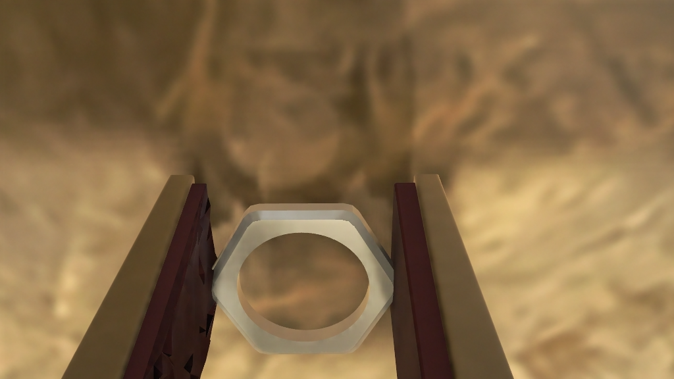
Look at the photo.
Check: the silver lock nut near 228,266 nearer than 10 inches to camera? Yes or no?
yes
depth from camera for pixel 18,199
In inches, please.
Measured from the camera, pixel 18,199 is 5.1 inches away.
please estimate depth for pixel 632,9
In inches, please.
Pixel 632,9 sits 4.4 inches from the camera.
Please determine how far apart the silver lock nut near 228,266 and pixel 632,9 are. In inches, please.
A straight line from the silver lock nut near 228,266 to pixel 632,9 would be 2.8 inches long.
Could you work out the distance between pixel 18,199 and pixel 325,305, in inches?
A string stretched from pixel 18,199 to pixel 325,305 would measure 2.2 inches.
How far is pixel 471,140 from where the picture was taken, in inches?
The z-distance from the camera to pixel 471,140 is 4.8 inches.
